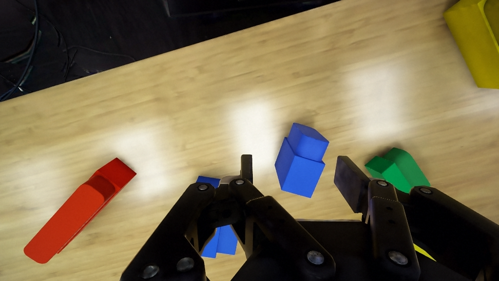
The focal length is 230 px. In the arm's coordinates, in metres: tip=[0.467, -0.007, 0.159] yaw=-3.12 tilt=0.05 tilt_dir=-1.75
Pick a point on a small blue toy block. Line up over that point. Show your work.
Small blue toy block: pixel (300, 159)
Going straight down, the gripper lands at: (276, 130)
Offset right in the picture ≈ 0.016 m
Offset up in the picture ≈ -0.012 m
Picture right, in the arm's axes = (cos(yaw), sin(yaw)) = (cos(-3.12), sin(-3.12)) = (-1.000, -0.022)
Picture up, in the arm's axes = (-sin(yaw), cos(yaw)) = (0.022, -1.000)
Move = offset right × picture right + offset up × picture up = 0.016 × (-1.000, -0.022) + (-0.012) × (0.022, -1.000) = (-0.016, 0.012) m
Goal = tip + move = (0.467, -0.007) + (-0.016, 0.012) = (0.451, 0.005) m
Distance to move = √((-0.016)² + 0.012²) = 0.02000 m
Already lined up (within 0.02 m)? 0.02000 ≥ 0.02, so no
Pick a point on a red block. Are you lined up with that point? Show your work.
Red block: pixel (63, 226)
Going straight down, the gripper lands at: (276, 130)
Offset right in the picture ≈ -0.226 m
Offset up in the picture ≈ -0.093 m
Picture right, in the arm's axes = (cos(yaw), sin(yaw)) = (cos(-3.12), sin(-3.12)) = (-1.000, -0.022)
Picture up, in the arm's axes = (-sin(yaw), cos(yaw)) = (0.022, -1.000)
Move = offset right × picture right + offset up × picture up = -0.226 × (-1.000, -0.022) + (-0.093) × (0.022, -1.000) = (0.224, 0.098) m
Goal = tip + move = (0.467, -0.007) + (0.224, 0.098) = (0.691, 0.091) m
Distance to move = √(0.224² + 0.098²) = 0.244 m
Lined up (within 0.02 m)? 0.244 ≥ 0.02, so no
